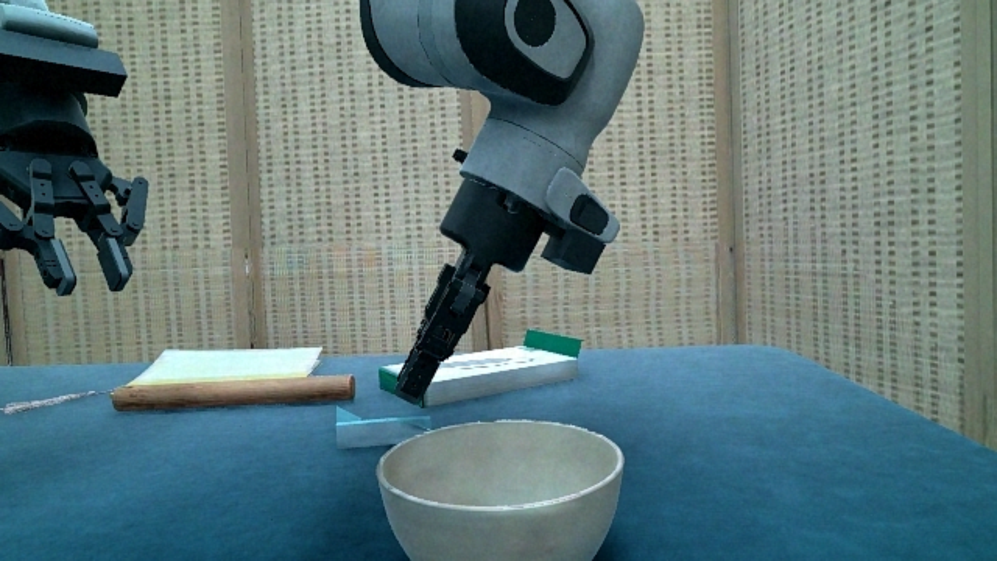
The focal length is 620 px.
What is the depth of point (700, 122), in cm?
124.8
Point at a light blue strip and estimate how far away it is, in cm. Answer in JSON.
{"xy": [374, 435], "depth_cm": 49.7}
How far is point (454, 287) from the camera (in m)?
0.43
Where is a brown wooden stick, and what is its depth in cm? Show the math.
Location: (184, 399)
Edges: (112, 399), (355, 387)
Apparent size = sqrt((355 - 112)^2 + (399 - 387)^2) = 243 px
Actual size: about 24.5 cm
Distance from the camera = focal length * actual size / apparent size = 620 * 24.5 / 243 = 62.5 cm
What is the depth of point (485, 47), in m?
0.39
